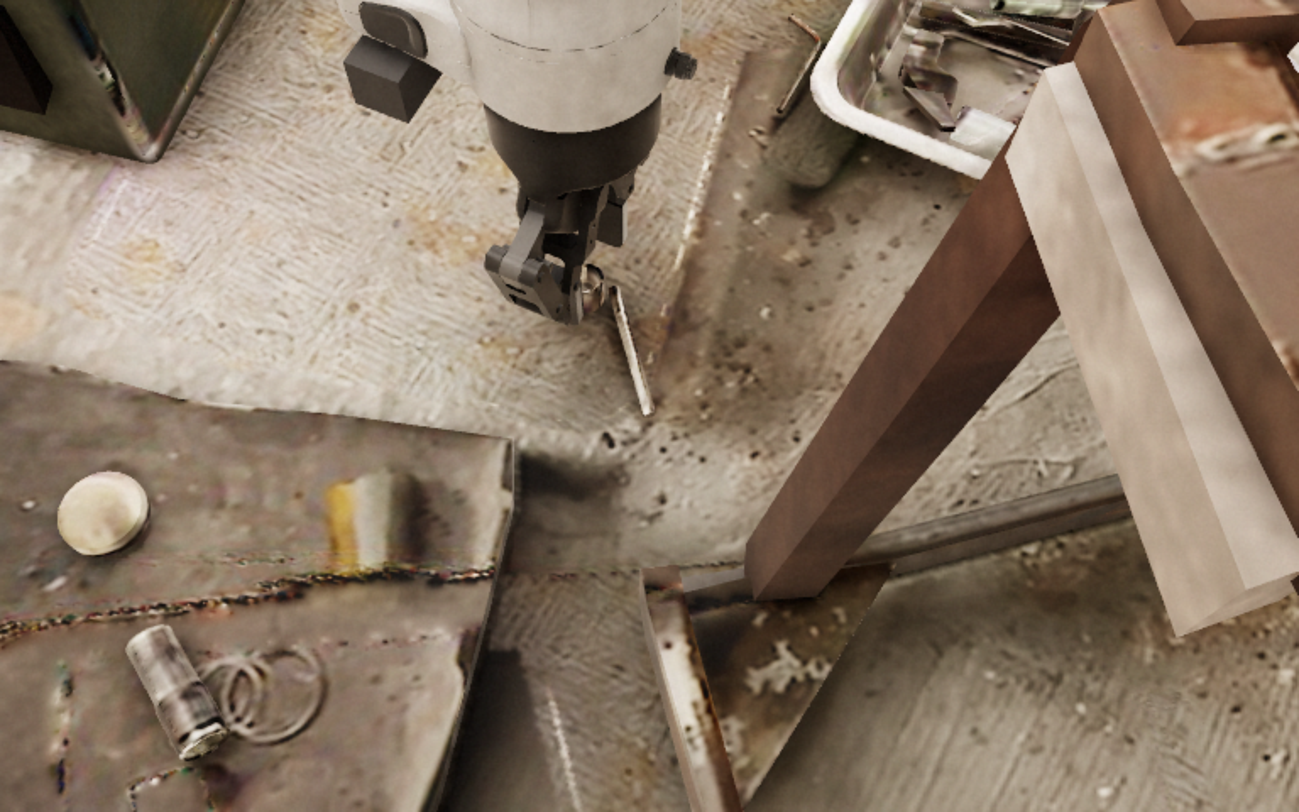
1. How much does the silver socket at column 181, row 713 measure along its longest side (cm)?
The estimated length of the silver socket at column 181, row 713 is 6.1 cm.
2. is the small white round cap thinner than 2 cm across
No
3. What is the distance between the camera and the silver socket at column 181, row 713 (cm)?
The photo places the silver socket at column 181, row 713 at a depth of 53.3 cm.
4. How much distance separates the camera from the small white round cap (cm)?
The estimated depth of the small white round cap from the camera is 58.7 cm.
